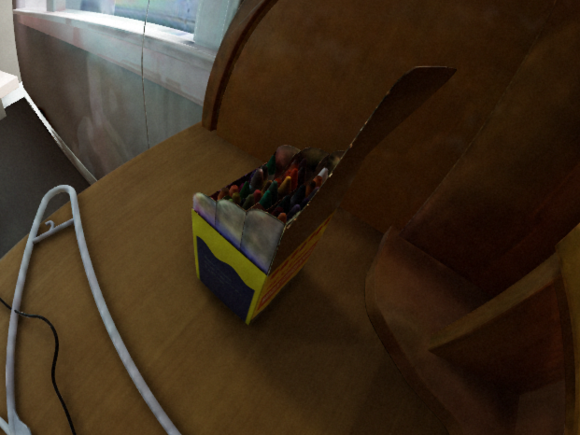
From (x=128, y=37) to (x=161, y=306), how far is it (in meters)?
0.46

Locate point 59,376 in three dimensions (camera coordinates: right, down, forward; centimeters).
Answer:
(-16.7, 11.3, 11.8)

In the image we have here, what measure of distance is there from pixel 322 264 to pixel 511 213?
0.18 meters

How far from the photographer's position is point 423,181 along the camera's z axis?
22.5cm

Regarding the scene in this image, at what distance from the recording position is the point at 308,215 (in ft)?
0.38

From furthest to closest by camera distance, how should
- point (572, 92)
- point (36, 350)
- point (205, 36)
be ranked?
point (205, 36), point (36, 350), point (572, 92)

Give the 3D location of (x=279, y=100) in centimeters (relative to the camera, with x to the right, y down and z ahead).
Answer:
(-1.1, -11.7, 25.2)

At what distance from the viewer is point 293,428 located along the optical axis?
145 mm

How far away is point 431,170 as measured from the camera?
0.21 metres

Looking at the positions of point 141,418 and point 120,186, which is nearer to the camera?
point 141,418

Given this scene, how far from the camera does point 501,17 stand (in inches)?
4.29

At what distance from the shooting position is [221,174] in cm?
28.4

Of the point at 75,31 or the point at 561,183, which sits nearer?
the point at 561,183

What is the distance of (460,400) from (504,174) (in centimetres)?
19.4

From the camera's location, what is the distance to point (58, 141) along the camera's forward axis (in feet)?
3.69

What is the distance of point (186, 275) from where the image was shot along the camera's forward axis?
202 millimetres

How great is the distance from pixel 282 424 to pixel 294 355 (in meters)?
0.05
